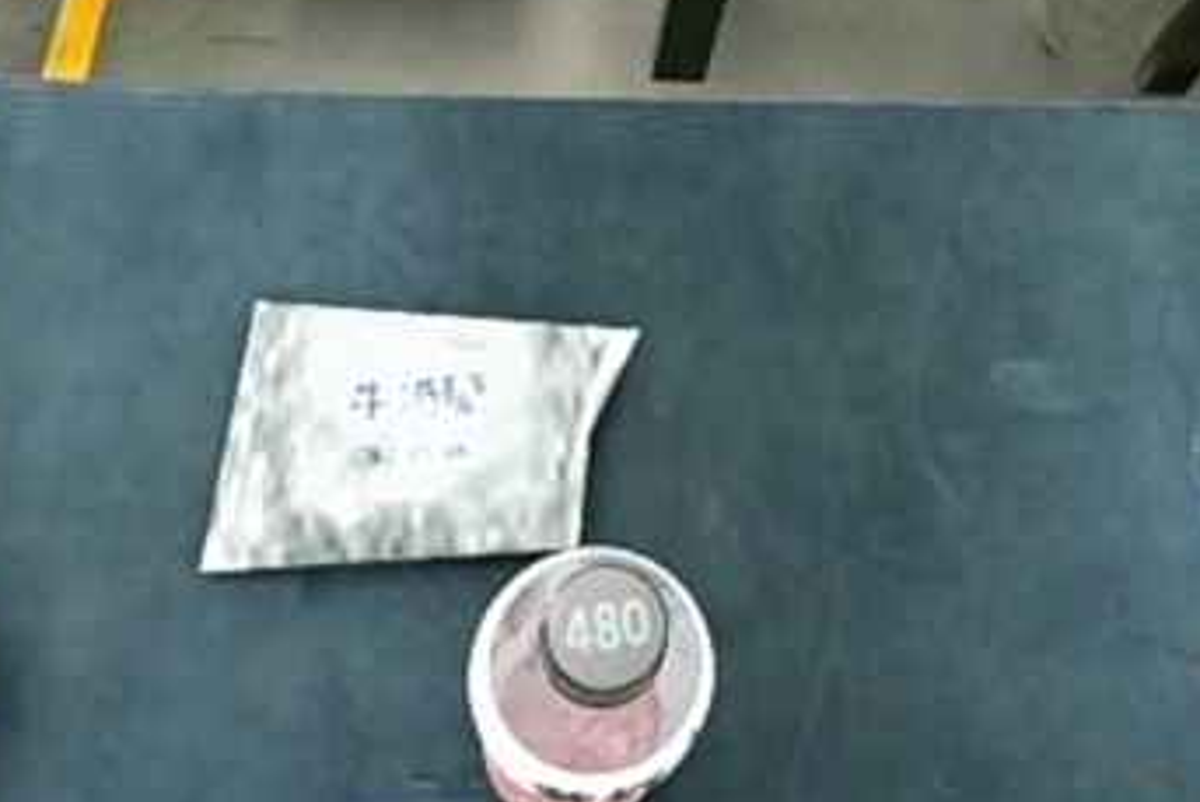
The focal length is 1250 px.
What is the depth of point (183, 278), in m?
0.542
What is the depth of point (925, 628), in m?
0.517
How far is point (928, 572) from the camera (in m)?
0.528
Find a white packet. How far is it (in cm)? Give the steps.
Position in the image: (393, 408)
Opposite edges: (227, 435), (583, 462)
Span in pixels = sqrt((583 - 227)^2 + (462 - 435)^2) = 357 px
Real span: about 14.0 cm
Depth = focal length * real span / span in pixels = 1250 * 14.0 / 357 = 49.0 cm
